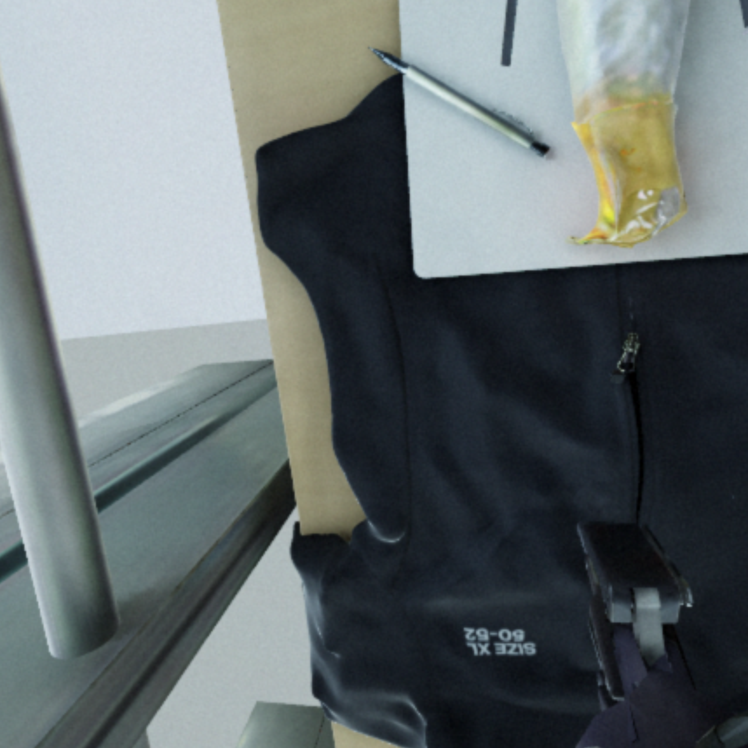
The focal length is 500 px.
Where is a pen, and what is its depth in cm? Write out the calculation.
Pixel: (410, 72)
Edge pixels: (376, 48), (549, 150)
Span in the image = √((549 - 376)² + (150 - 48)²) = 201 px
True span ≈ 13.8 cm
Distance from the camera = focal length · true span / span in the image = 500 · 13.8 / 201 = 34.3 cm
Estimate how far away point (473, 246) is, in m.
0.36
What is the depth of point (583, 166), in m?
0.33
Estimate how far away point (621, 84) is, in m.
0.26
